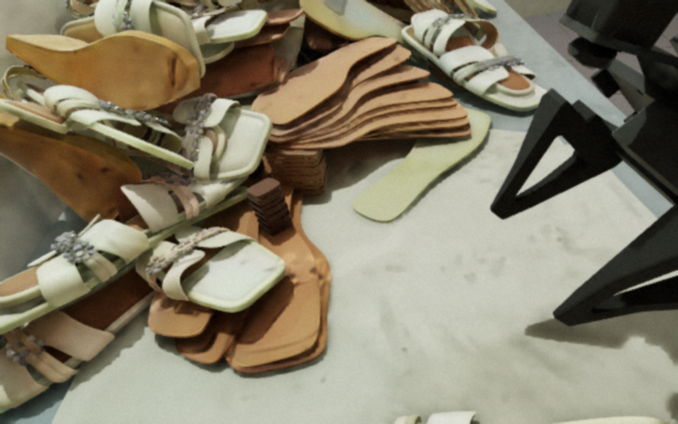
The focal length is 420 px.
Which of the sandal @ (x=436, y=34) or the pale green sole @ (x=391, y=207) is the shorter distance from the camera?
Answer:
the pale green sole
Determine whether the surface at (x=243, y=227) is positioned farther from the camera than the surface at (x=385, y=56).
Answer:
no
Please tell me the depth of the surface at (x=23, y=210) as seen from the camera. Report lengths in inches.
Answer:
19.0 inches
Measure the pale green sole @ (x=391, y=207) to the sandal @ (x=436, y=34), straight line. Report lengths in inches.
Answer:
12.9 inches
